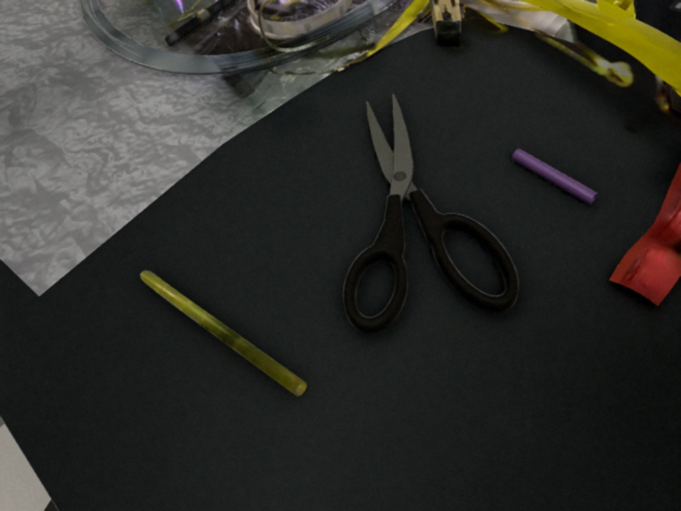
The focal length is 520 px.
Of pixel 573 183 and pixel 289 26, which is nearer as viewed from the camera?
pixel 573 183

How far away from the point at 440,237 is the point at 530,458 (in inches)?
4.39

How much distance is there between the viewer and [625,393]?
0.223 metres

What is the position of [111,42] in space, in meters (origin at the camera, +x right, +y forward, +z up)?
(-0.190, 0.429, 0.177)

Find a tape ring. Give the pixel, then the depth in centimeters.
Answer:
[299,24], 39.0 centimeters

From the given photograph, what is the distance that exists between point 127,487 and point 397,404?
0.425 feet

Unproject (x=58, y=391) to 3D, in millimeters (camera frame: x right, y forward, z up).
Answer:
(-146, 269, -71)

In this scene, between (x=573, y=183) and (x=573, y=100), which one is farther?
(x=573, y=100)

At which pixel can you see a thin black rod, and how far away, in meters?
(188, 28), 0.419 meters

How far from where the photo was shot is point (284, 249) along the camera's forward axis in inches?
11.56

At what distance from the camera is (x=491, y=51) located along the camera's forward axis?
0.354 metres

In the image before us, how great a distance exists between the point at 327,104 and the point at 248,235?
0.372 ft

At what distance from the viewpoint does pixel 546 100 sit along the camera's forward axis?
0.321m

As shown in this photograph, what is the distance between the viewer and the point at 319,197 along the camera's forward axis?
310 mm

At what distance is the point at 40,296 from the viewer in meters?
0.305

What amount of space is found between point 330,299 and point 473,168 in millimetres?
115

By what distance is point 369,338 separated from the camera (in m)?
0.256

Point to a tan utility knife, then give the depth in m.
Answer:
(451,29), 0.355 m

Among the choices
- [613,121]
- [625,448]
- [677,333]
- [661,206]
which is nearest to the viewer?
[625,448]

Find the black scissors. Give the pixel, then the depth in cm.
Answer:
(387, 239), 27.3 cm

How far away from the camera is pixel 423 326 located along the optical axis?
0.255 metres
